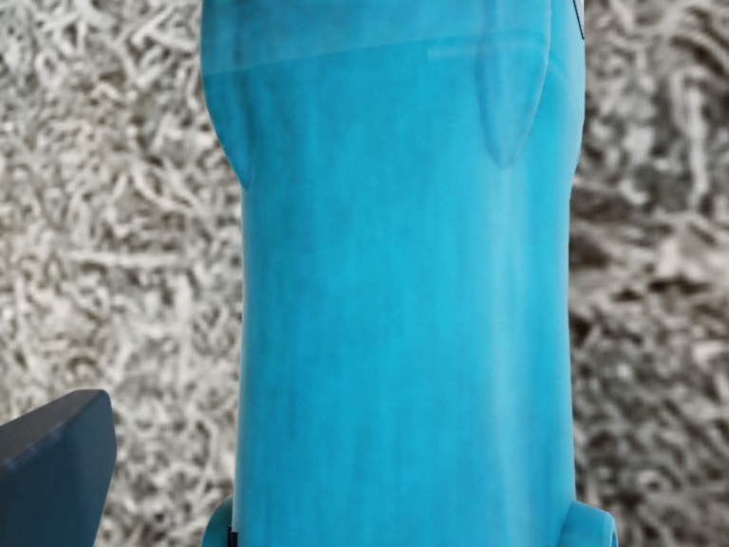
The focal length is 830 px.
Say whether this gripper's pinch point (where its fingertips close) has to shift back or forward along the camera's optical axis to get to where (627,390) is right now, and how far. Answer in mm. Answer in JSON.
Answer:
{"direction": "forward", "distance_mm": 60}

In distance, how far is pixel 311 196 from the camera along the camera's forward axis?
12.7cm

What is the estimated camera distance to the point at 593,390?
0.572 feet

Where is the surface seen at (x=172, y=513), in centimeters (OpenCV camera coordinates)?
(-4.7, 5.9, 20.2)

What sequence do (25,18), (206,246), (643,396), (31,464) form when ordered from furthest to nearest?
(25,18) > (206,246) > (643,396) > (31,464)

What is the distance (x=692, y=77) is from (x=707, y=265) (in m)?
0.04

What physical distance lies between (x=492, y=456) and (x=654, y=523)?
69 millimetres

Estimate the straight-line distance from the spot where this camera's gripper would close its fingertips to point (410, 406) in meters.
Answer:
0.006

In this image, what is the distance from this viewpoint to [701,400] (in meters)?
0.17

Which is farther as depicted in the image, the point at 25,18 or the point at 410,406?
the point at 25,18

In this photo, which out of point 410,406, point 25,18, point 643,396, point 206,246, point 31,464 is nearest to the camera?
point 31,464

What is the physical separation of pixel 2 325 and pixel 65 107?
58 mm

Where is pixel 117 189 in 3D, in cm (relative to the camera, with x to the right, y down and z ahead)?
(-6.2, -2.1, 20.7)

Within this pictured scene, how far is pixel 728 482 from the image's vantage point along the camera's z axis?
0.531 ft

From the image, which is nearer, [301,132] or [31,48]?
[301,132]

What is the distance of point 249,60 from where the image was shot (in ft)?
0.44

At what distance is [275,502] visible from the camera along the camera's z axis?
123 millimetres

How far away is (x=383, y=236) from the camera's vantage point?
4.81 inches

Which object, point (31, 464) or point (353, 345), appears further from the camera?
point (353, 345)

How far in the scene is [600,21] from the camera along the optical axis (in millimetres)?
182

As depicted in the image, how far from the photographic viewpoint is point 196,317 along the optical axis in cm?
20.2

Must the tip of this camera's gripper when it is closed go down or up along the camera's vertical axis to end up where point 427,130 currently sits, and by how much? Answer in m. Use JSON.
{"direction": "up", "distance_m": 0.041}

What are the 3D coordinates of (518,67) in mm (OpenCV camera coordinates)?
(22, -30, 119)

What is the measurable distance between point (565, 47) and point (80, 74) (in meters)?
0.14

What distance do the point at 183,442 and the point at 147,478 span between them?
0.01 metres

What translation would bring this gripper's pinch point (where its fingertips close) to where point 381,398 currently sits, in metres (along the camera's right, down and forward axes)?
(-0.007, -0.002, 0.007)

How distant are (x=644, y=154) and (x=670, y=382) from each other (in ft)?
0.16
